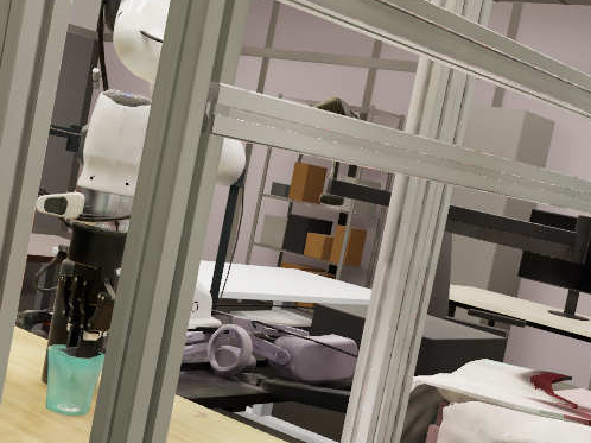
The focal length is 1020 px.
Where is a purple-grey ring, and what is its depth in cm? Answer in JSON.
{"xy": [226, 364], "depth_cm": 193.4}
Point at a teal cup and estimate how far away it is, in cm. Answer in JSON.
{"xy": [65, 397], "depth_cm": 135.6}
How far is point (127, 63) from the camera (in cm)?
155.7
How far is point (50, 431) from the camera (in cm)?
127.8
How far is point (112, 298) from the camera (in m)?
1.332
